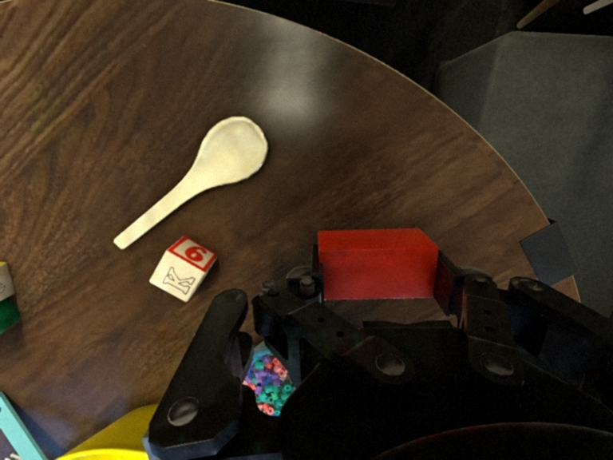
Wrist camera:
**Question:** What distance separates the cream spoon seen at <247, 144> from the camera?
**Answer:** ~193 mm.

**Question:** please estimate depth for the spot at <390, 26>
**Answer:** ~973 mm.

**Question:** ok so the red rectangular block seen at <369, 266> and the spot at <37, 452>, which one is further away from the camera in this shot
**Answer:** The spot at <37, 452>.

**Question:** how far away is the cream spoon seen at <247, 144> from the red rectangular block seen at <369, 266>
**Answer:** ~115 mm.

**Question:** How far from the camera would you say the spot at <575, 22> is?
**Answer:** ~959 mm.

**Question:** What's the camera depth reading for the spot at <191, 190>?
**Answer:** ~200 mm.

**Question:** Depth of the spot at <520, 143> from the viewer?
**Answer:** ~694 mm.

